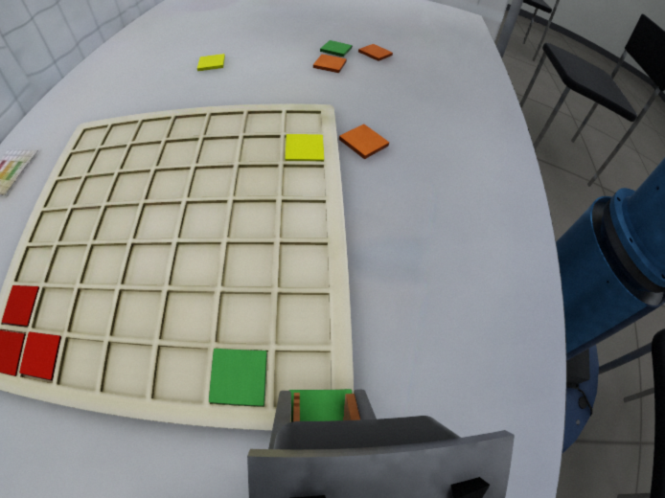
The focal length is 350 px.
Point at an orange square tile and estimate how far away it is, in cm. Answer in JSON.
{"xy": [358, 140], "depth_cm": 22.5}
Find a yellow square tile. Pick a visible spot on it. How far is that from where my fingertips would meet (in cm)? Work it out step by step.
Where the fingertips would meet: pixel (321, 408), depth ≈ 12.1 cm
Yellow square tile: pixel (299, 142), depth ≈ 22.0 cm
Forward = object depth − fingertip depth = 22.0 − 12.1 = 9.9 cm
Right of the fingertips ≈ -0.7 cm
Down from the fingertips ≈ -13.5 cm
Distance = √(forward² + right² + down²) = √(9.9² + (-0.7)² + (-13.5)²) = 16.8 cm
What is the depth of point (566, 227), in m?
1.120
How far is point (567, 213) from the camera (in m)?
1.156
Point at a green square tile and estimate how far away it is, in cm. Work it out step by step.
Position in the image: (240, 380)
Opposite edges: (210, 376), (266, 378)
Apparent size = √((266 − 210)² + (378 − 376)²) = 56 px
True size ≈ 2.5 cm
Depth = focal length × true size / apparent size = 350 × 2.5 / 56 = 15.6 cm
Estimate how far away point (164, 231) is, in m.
0.192
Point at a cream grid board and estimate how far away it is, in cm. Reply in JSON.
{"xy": [136, 288], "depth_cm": 17.2}
